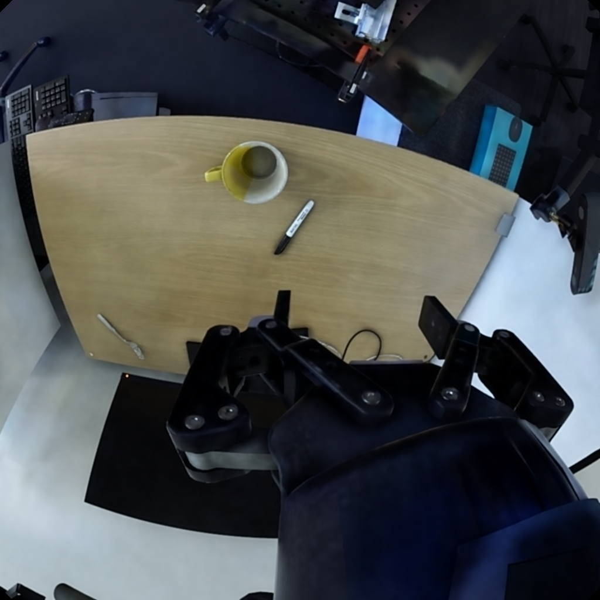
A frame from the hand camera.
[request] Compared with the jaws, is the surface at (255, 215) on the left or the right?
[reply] Left
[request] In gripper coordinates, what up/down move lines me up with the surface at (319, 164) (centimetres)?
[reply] Up by 9cm
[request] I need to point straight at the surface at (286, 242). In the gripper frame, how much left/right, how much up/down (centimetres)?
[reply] Left by 7cm and down by 7cm
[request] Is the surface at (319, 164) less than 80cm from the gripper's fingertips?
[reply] Yes
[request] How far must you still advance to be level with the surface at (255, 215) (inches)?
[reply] Approx. 16in
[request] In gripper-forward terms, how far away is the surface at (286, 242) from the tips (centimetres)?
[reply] Approx. 42cm
